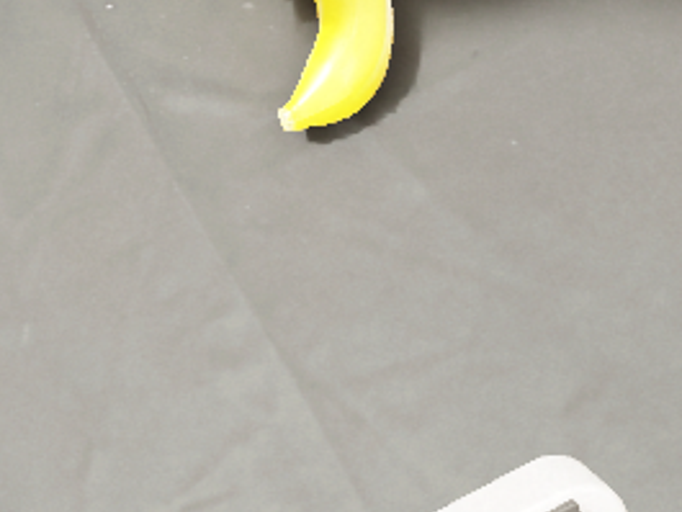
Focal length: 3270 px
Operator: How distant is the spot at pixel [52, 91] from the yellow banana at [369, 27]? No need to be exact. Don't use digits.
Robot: Fourteen centimetres
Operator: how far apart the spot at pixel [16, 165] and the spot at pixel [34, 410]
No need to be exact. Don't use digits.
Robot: Eleven centimetres
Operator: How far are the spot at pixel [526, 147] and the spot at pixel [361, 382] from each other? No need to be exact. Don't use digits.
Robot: Thirteen centimetres
